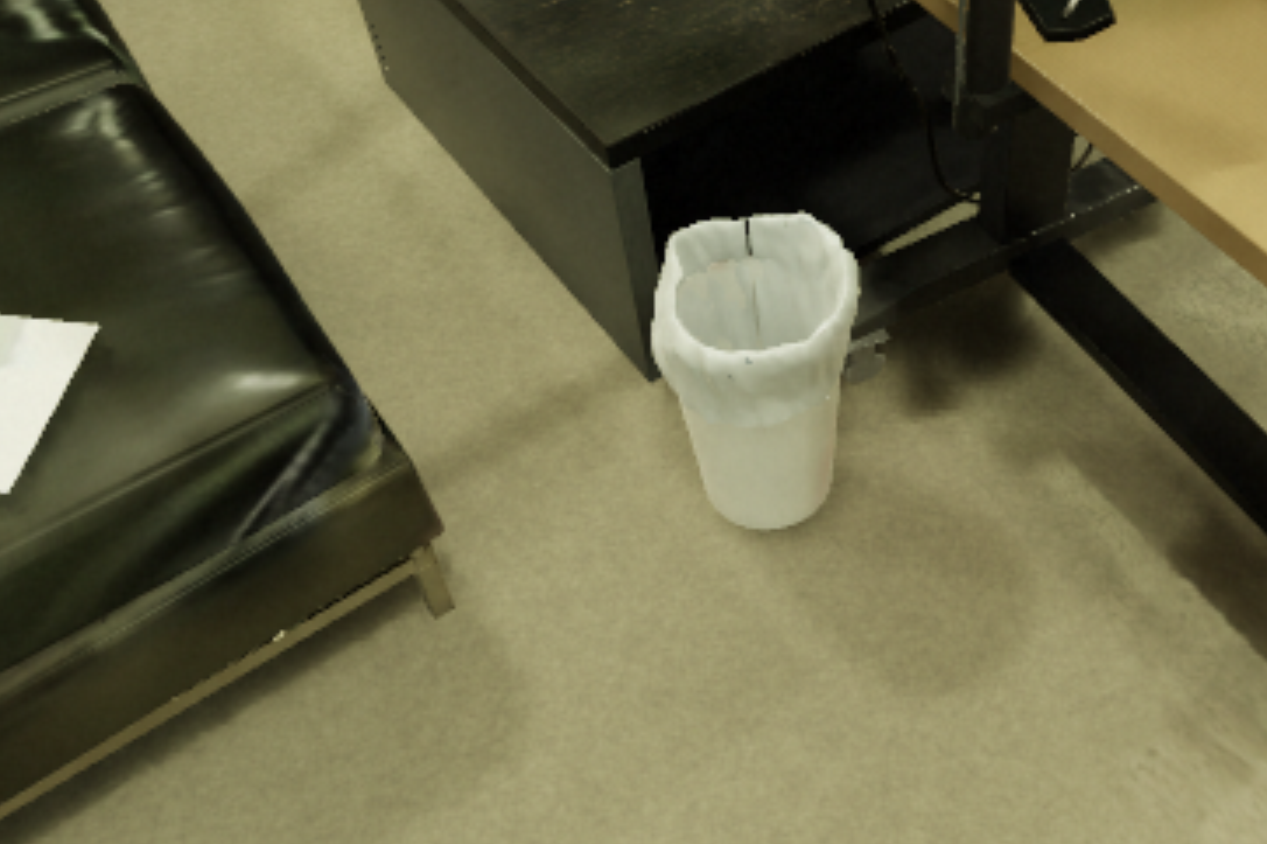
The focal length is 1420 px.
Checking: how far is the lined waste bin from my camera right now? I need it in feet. Around 4.5 ft.
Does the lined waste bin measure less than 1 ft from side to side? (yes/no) Yes.
